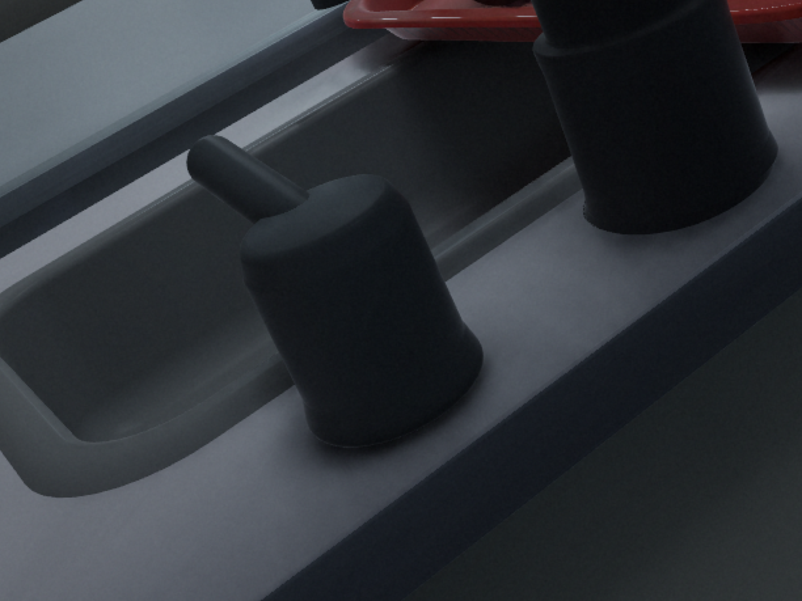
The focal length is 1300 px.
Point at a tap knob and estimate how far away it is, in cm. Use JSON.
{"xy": [357, 308], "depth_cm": 24.0}
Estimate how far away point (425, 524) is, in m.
0.232
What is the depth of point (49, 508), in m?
0.282
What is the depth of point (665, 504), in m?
0.267
